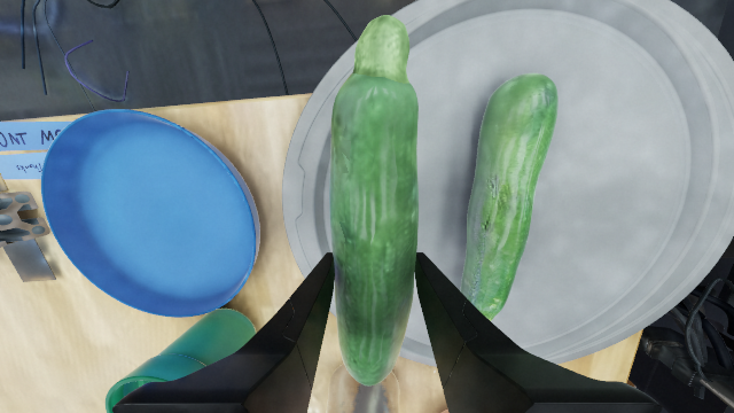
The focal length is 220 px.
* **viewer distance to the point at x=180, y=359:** 0.162m
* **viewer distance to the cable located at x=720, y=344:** 0.217m
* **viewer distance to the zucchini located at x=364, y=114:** 0.081m
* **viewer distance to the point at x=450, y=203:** 0.184m
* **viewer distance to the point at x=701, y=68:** 0.142m
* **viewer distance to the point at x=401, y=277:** 0.104m
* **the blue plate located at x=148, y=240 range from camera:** 0.208m
